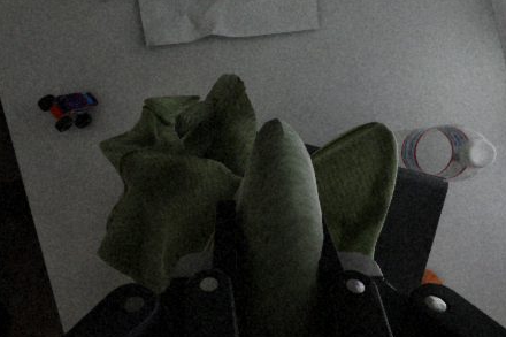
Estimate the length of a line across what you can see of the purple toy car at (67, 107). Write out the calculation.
Physical size ≈ 5.1 cm
Edges: (67, 94), (69, 128)
Size in pixels = √((69 - 67)² + (128 - 94)²) = 34 px
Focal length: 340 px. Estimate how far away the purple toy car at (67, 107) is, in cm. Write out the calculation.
Distance = focal length · physical size / size in pixels = 340 · 5.1 / 34 = 51.0 cm
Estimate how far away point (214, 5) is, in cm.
52.8
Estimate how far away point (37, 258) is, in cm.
136.0
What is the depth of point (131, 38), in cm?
54.7
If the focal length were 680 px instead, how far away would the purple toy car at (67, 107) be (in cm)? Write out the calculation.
Distance = focal length · physical size / size in pixels = 680 · 5.1 / 34 = 102.0 cm
